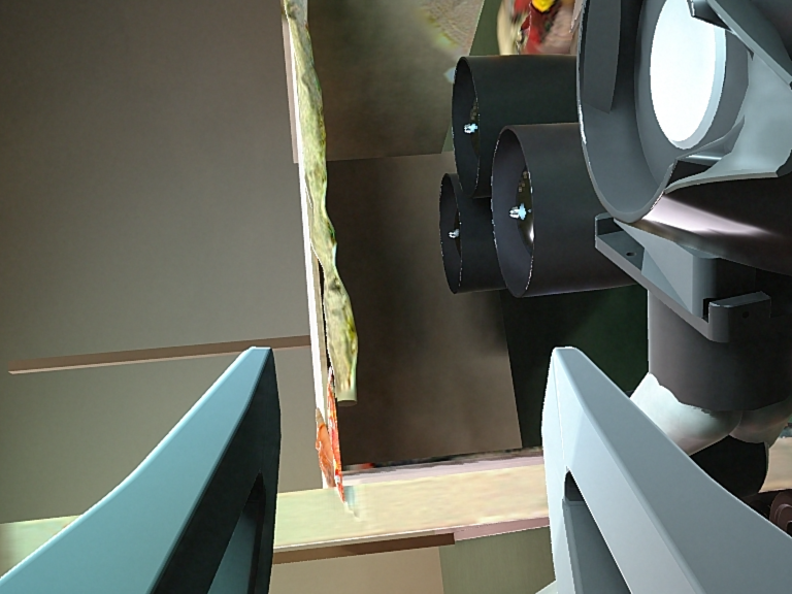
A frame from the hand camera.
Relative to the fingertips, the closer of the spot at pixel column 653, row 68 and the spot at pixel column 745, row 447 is the spot at pixel column 653, row 68.
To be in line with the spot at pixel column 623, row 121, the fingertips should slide 6.1 cm right.
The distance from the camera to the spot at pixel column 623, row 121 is 24.5 cm.
